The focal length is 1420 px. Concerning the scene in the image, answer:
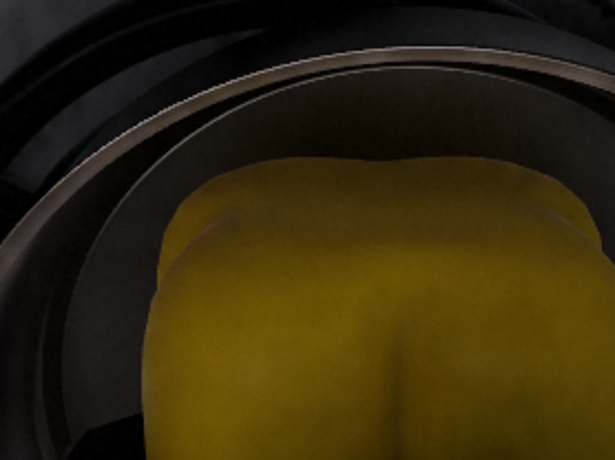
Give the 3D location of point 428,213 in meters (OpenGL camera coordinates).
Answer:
(0.010, 0.001, -0.117)

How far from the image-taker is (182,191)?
6.29 inches

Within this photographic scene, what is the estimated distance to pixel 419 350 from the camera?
0.11m

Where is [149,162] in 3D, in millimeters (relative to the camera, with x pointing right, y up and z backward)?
(-18, 7, -159)

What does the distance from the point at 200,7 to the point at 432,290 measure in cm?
5.6

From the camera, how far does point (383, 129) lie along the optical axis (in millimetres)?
157

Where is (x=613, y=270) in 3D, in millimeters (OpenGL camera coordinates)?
(25, -3, -115)

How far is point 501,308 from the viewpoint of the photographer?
0.11 metres

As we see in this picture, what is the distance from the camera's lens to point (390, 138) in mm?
157

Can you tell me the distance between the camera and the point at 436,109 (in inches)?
6.12

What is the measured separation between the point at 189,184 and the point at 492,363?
0.197 ft

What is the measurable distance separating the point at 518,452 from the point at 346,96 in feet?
0.19

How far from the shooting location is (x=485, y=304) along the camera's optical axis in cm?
10.8

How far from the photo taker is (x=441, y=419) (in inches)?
4.36

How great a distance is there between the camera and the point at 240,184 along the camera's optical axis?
4.91 inches

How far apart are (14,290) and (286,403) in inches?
2.36
